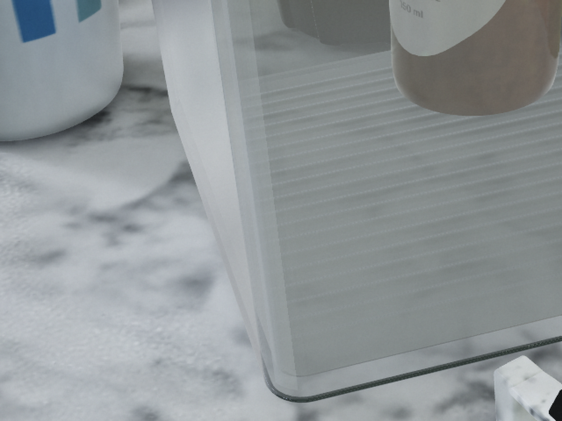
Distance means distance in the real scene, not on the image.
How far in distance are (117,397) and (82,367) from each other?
0.015 m

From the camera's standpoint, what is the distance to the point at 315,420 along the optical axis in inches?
10.42

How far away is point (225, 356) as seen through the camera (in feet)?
0.934

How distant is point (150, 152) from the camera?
36.3cm

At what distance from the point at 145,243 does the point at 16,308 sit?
4.0 centimetres

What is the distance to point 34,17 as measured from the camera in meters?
0.347

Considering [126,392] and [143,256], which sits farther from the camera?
[143,256]

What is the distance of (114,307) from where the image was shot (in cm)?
30.4

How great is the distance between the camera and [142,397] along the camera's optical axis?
0.905 feet

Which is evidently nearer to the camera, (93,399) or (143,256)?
(93,399)

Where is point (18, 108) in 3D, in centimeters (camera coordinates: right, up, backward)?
(-8.1, 3.1, -36.4)

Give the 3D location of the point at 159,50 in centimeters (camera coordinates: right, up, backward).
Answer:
(-4.3, 5.6, -41.7)

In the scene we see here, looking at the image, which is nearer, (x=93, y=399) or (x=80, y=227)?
(x=93, y=399)

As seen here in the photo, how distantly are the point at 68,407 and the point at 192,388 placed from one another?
0.029 meters

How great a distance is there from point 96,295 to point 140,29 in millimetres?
152

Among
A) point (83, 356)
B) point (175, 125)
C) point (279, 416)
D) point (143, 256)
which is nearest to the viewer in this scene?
point (279, 416)

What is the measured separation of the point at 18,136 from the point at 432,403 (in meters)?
0.171

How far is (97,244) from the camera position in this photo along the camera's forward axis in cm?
32.7

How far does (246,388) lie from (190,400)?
13 millimetres

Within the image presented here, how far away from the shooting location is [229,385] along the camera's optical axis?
0.276 meters

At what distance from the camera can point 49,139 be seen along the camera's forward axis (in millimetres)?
374

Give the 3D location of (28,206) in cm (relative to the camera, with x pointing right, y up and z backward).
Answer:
(-7.3, 0.1, -34.5)

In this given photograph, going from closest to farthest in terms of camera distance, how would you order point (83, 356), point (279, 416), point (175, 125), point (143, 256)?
point (279, 416)
point (83, 356)
point (143, 256)
point (175, 125)
